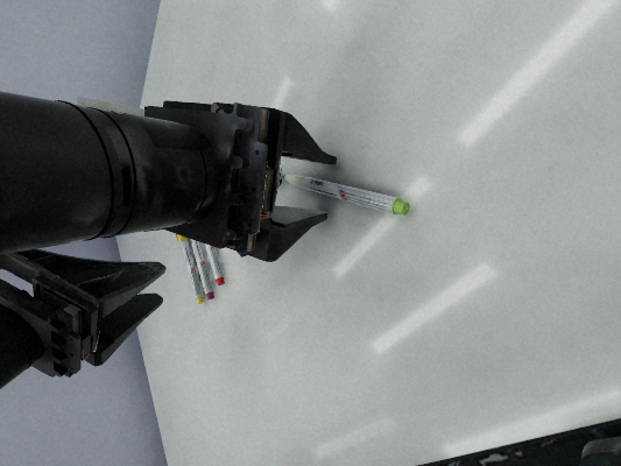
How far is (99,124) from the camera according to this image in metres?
0.122

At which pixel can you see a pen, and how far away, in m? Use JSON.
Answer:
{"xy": [364, 197], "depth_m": 0.213}

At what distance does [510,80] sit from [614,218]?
0.080m

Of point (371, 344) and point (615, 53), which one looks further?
point (371, 344)

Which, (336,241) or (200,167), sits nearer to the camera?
(200,167)

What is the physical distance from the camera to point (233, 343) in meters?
0.394

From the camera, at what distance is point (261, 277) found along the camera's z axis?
337 mm

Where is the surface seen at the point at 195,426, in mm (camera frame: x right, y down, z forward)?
(-188, 318, 513)

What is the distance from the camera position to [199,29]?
415 mm

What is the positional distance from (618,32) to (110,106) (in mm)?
263

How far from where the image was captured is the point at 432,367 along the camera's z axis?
193 millimetres

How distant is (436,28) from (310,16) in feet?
0.403

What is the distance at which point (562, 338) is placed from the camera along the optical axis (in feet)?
0.467

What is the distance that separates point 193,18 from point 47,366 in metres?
0.438

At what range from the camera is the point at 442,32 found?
17.7cm

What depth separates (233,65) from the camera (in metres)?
0.355

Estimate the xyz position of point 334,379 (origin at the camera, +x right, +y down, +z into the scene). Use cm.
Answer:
(2.1, 12.3, 26.0)

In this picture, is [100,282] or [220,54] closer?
[100,282]
